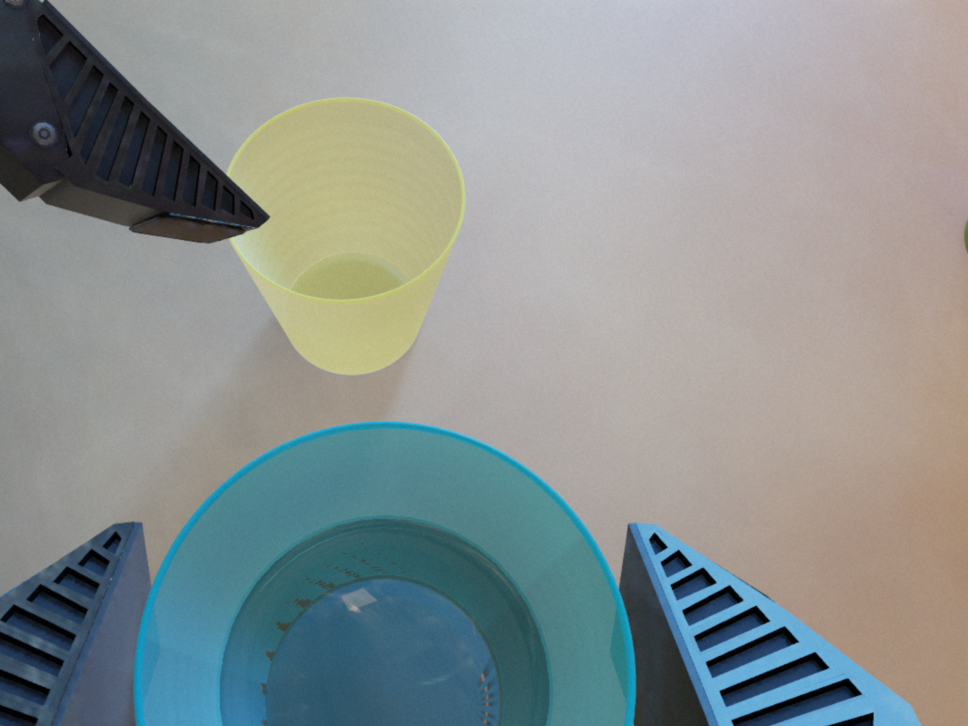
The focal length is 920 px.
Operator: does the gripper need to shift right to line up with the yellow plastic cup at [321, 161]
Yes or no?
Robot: No
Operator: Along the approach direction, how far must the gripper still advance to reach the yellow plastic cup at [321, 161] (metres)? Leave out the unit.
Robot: 0.20
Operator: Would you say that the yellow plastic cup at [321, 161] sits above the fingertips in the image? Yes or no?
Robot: Yes
